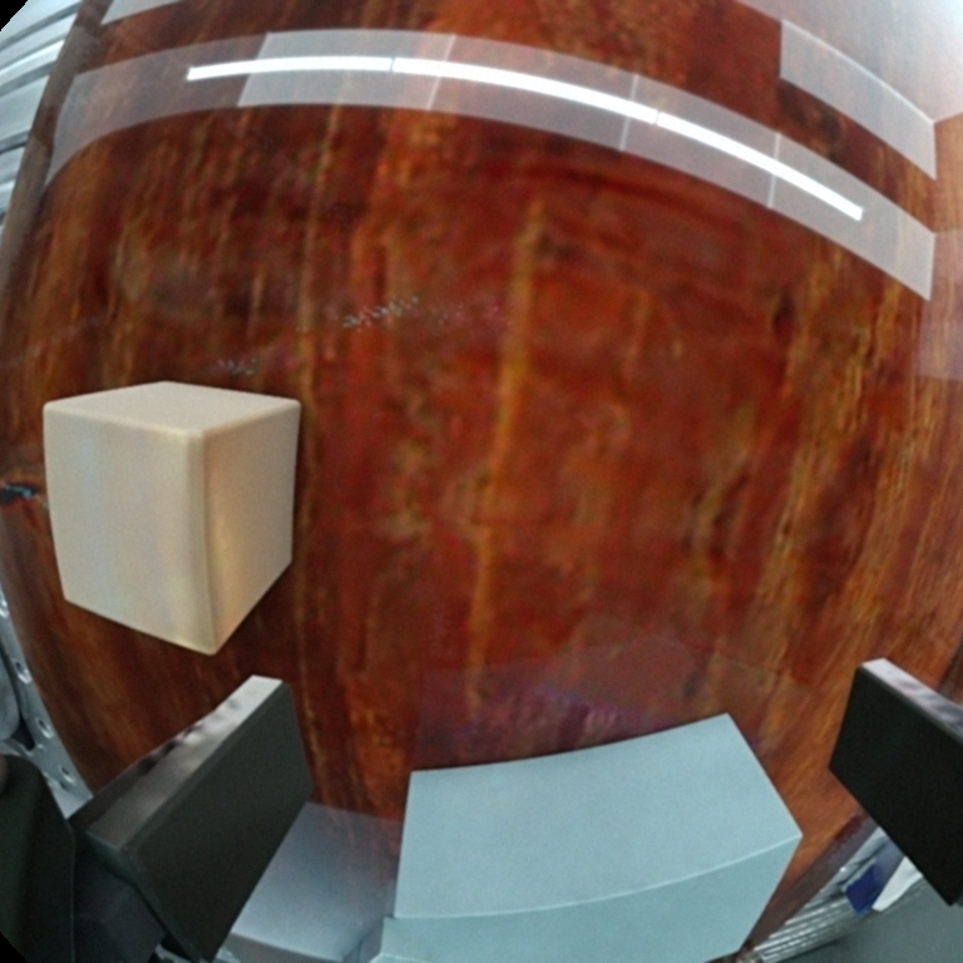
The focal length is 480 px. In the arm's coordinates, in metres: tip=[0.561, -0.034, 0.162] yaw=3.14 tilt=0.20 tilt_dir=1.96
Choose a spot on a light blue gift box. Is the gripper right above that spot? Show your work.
Light blue gift box: pixel (507, 847)
Going straight down, the gripper lands at: (530, 523)
Error right in the image ~ -0.012 m
Error up in the image ~ -0.112 m
Image right, in the arm's axes = (cos(yaw), sin(yaw)) = (cos(3.14), sin(3.14)) = (-1.000, 0.002)
Image up, in the arm's axes = (-sin(yaw), cos(yaw)) = (-0.002, -1.000)
Move = error right * image right + error up * image up = -0.012 * (-1.000, 0.002) + (-0.112) * (-0.002, -1.000) = (0.012, 0.112) m
Target = tip + move = (0.561, -0.034) + (0.012, 0.112) = (0.573, 0.078) m
Length of the move = sqrt(0.012**2 + 0.112**2) = 0.113 m
Lined up (within 0.02 m)? 0.113 >= 0.02, so no
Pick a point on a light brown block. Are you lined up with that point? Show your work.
Light brown block: pixel (198, 469)
Going straight down, the gripper lands at: (530, 523)
Error right in the image ~ -0.074 m
Error up in the image ~ 0.034 m
Image right, in the arm's axes = (cos(yaw), sin(yaw)) = (cos(3.14), sin(3.14)) = (-1.000, 0.002)
Image up, in the arm's axes = (-sin(yaw), cos(yaw)) = (-0.002, -1.000)
Move = error right * image right + error up * image up = -0.074 * (-1.000, 0.002) + 0.034 * (-0.002, -1.000) = (0.074, -0.034) m
Target = tip + move = (0.561, -0.034) + (0.074, -0.034) = (0.635, -0.068) m
Length of the move = sqrt(0.074**2 + (-0.034)**2) = 0.081 m
Lined up (within 0.02 m)? 0.081 >= 0.02, so no
